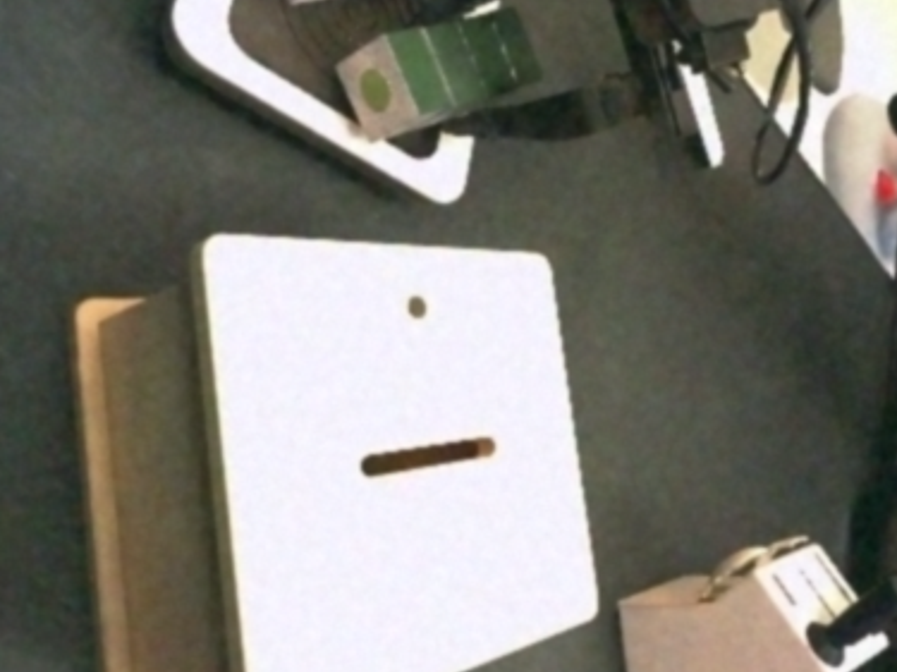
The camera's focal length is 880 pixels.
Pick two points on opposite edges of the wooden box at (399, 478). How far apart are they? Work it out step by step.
Real size: about 18.2 cm
Endpoints: (84, 505), (578, 463)
Size in the image = sqrt((578 - 84)^2 + (505 - 463)^2) = 496 px
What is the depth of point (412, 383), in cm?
30.5
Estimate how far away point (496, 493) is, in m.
0.325
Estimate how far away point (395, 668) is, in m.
0.281
